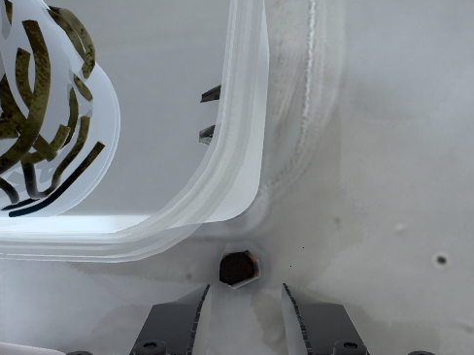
> For the fingertips to meet the dark brown chunk at pixel (x=247, y=264), what sideways, vertical and forward/back shift is required? [mm]
right by 0, up by 4 and forward by 19
> For the fingertips to meet the spot at pixel (x=80, y=88), what sideways, vertical and forward/back shift is required? [mm]
left by 62, up by 69 and forward by 30
> For the fingertips to meet the spot at pixel (x=56, y=172), what sideways, vertical and forward/back shift is required? [mm]
left by 67, up by 39 and forward by 16
